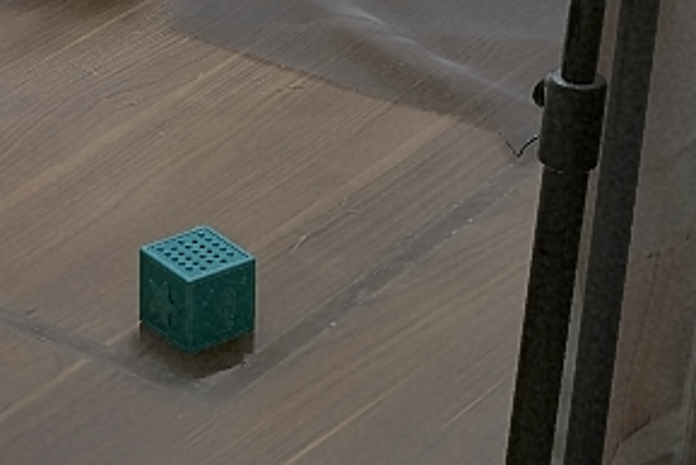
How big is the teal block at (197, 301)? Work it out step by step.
Physical size: about 8.2 cm
Opposite edges: (197, 228), (197, 351)
Size in pixels = 351 - 228 = 123 px
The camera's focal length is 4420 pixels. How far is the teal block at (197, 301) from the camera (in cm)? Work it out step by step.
Distance = focal length * physical size / size in pixels = 4420 * 8.2 / 123 = 294.7 cm
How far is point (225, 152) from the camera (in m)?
3.053
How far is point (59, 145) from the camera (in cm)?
306.9
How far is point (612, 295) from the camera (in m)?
2.360
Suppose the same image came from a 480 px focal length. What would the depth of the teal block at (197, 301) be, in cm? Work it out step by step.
Distance = focal length * physical size / size in pixels = 480 * 8.2 / 123 = 32.0 cm
